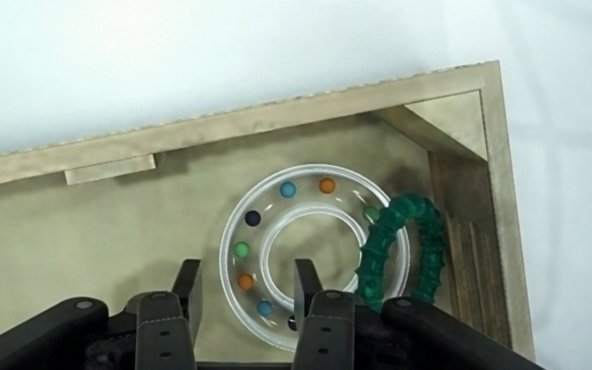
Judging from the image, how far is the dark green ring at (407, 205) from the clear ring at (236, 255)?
73mm.

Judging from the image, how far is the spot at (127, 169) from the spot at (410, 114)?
102mm.

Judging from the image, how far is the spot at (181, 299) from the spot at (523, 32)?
197mm.

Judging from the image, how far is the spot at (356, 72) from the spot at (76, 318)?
157mm.

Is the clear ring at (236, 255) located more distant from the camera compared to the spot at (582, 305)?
No.

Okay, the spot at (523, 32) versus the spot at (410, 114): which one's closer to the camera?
The spot at (410, 114).

